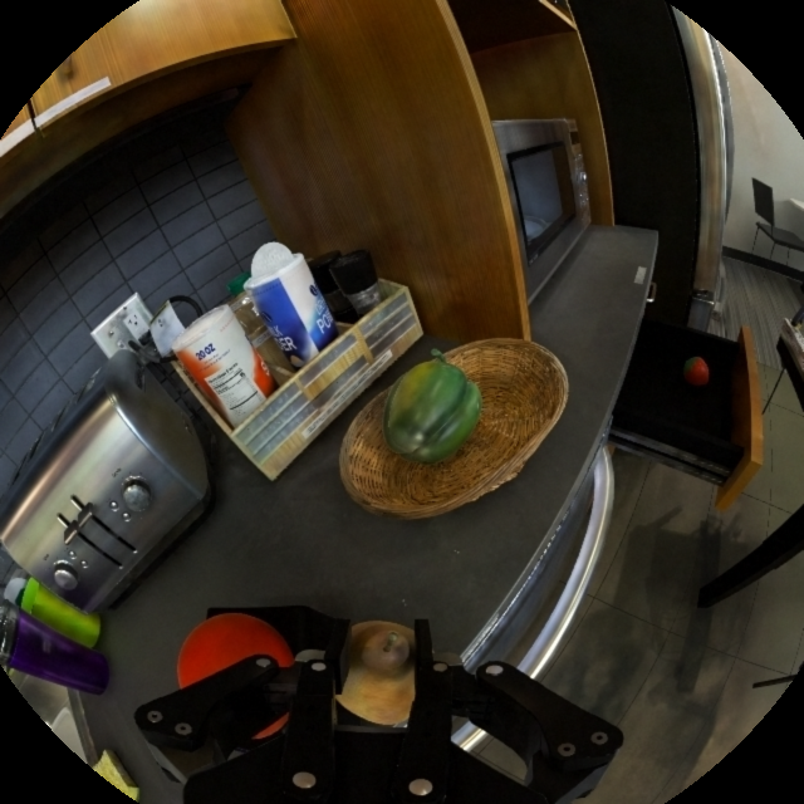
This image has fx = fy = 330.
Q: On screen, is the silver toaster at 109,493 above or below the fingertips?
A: In the shot, the silver toaster at 109,493 is above the fingertips.
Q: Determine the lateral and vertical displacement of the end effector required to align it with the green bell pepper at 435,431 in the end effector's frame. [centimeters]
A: To line the gripper up with the green bell pepper at 435,431 in its own frame, it should move 3.5 cm right and 10.3 cm up.
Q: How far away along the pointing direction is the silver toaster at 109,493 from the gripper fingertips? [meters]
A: About 0.115 m.
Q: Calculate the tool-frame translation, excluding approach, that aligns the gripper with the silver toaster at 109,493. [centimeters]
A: It's 30.7 cm left and 2.7 cm up.
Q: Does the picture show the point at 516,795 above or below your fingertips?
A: The point at 516,795 appears below the fingertips in the picture.
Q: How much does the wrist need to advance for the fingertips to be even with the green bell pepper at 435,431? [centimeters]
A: 11.5 cm more.
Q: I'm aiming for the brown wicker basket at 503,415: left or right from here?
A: Right, no doubt.
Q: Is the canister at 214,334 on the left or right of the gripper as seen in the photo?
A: I'm going with left.
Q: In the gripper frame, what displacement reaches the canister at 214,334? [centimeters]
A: You'd move 17.2 cm left, 19.3 cm up and 12.4 cm forward.
